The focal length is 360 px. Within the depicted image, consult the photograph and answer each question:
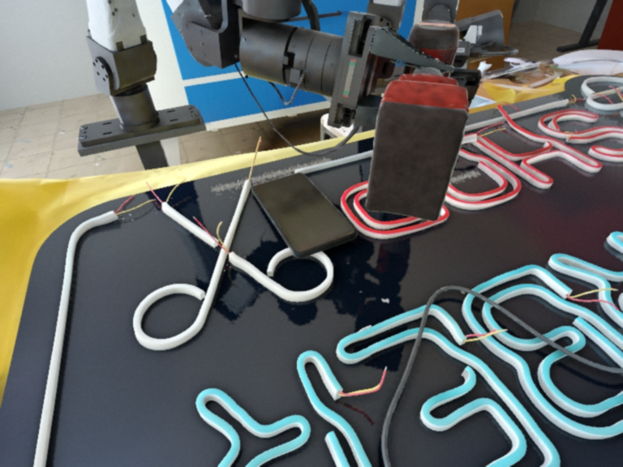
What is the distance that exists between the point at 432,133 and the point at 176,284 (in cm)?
28.6

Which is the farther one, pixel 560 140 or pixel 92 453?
pixel 560 140

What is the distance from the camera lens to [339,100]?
352mm

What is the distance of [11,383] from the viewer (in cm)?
31.5

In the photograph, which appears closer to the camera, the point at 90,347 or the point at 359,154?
the point at 90,347

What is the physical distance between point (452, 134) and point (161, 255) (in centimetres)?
33.5

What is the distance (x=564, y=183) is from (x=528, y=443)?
37.4 centimetres

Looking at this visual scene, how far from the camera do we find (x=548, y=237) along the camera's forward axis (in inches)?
16.73

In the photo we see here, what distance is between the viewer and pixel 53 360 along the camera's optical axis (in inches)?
12.61

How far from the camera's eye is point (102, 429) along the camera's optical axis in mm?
285

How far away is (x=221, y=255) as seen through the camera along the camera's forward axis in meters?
0.408

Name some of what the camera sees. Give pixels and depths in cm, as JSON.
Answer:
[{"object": "black phone", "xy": [298, 209], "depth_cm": 45.6}, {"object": "soldering iron cable", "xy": [410, 360], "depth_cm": 30.5}]

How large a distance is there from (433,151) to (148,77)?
1.674 feet

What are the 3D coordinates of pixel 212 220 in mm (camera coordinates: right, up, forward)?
(-127, 16, 466)

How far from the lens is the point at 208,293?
1.214 ft

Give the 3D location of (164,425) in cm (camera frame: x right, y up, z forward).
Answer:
(-11.6, -15.1, 28.6)

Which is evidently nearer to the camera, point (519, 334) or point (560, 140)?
point (519, 334)

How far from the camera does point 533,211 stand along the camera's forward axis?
461 millimetres
